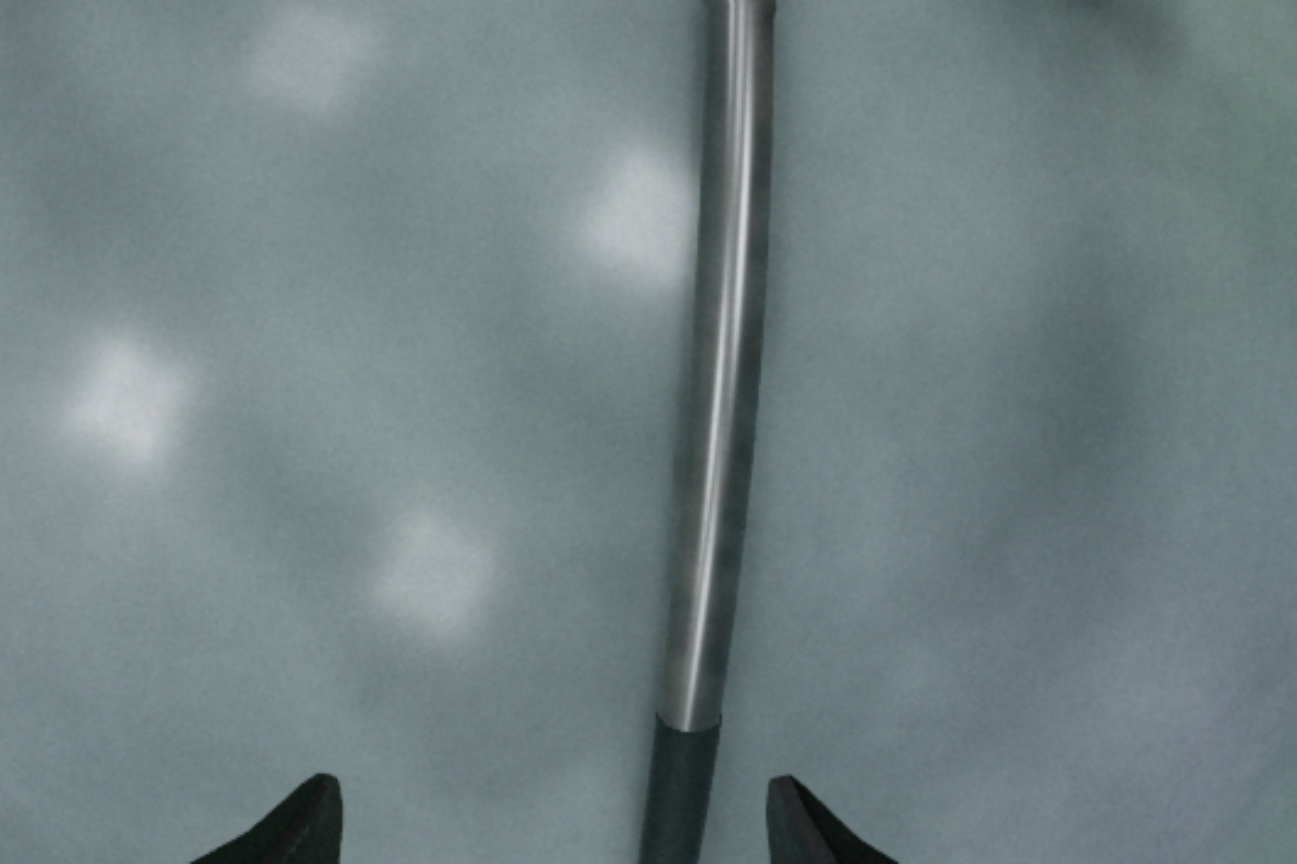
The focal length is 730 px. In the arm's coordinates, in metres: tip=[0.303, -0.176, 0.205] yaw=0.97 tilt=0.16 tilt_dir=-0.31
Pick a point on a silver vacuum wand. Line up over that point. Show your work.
Silver vacuum wand: pixel (732, 441)
Going straight down, the gripper lands at: (548, 517)
Gap right in the image ≈ 0.077 m
Gap up in the image ≈ 0.042 m
Image right, in the arm's axes = (cos(yaw), sin(yaw)) = (cos(0.97), sin(0.97)) = (0.565, 0.825)
Image up, in the arm's axes = (-sin(yaw), cos(yaw)) = (-0.825, 0.565)
Move = gap right × image right + gap up × image up = 0.077 × (0.565, 0.825) + 0.042 × (-0.825, 0.565) = (0.009, 0.087) m
New position = tip + move = (0.303, -0.176) + (0.009, 0.087) = (0.312, -0.089) m
Length of the move = √(0.009² + 0.087²) = 0.087 m
Already lined up (within 0.02 m)? 0.087 ≥ 0.02, so no
